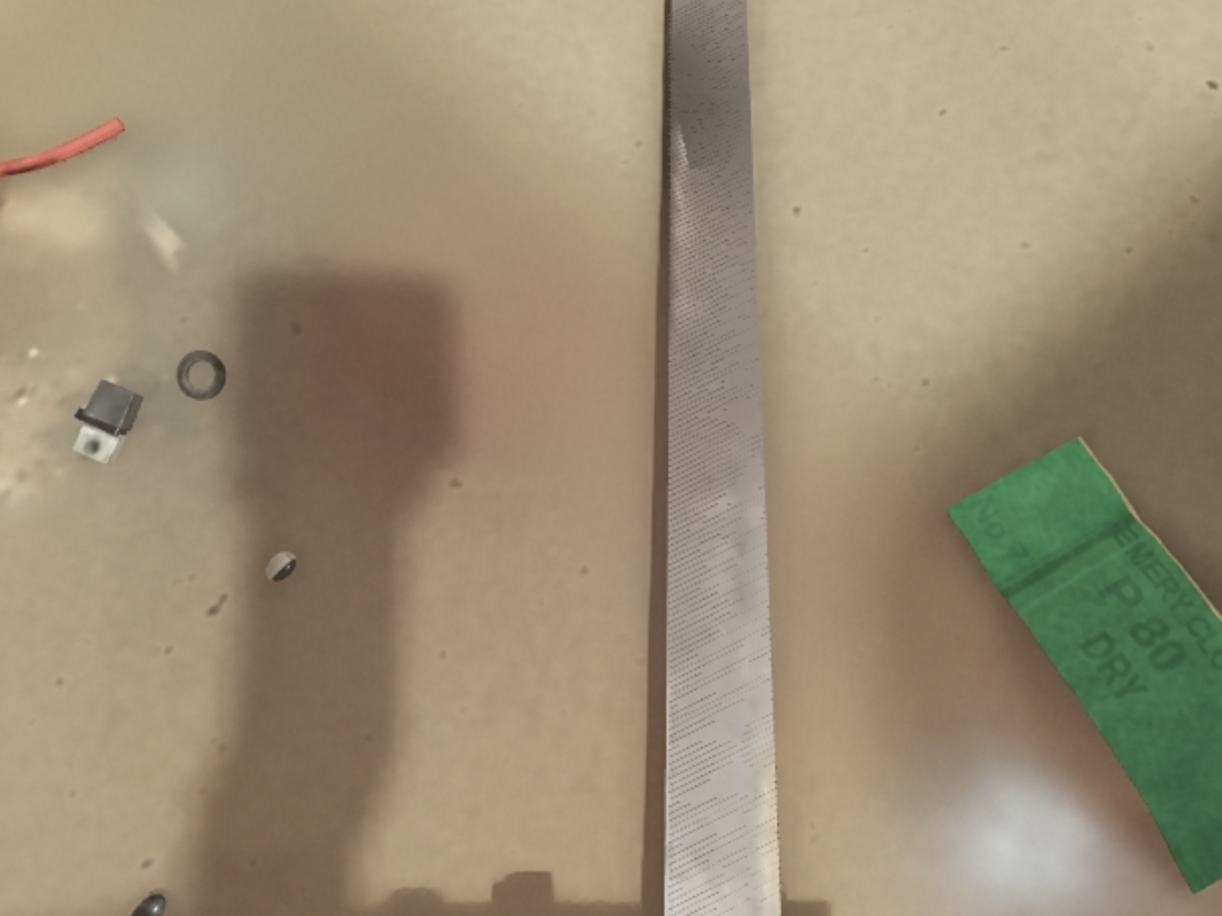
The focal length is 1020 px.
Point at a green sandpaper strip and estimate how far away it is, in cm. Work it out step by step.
Location: (1176, 703)
Edges: (1079, 698), (1216, 610)
Span in pixels = sqrt((1216 - 1079)^2 + (698 - 610)^2) = 163 px
Physical span: about 3.7 cm
Depth = focal length * physical span / span in pixels = 1020 * 3.7 / 163 = 23.2 cm
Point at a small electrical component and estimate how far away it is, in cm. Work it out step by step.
Location: (119, 417)
Edges: (88, 456), (118, 386)
Span in pixels = sqrt((118 - 88)^2 + (456 - 386)^2) = 76 px
Physical span: about 1.8 cm
Depth = focal length * physical span / span in pixels = 1020 * 1.8 / 76 = 24.2 cm
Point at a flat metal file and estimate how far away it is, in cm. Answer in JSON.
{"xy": [707, 852], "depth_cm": 21.3}
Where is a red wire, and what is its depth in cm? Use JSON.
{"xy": [13, 170], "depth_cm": 26.8}
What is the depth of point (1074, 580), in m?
0.233
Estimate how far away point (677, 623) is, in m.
0.226
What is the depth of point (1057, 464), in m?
0.244
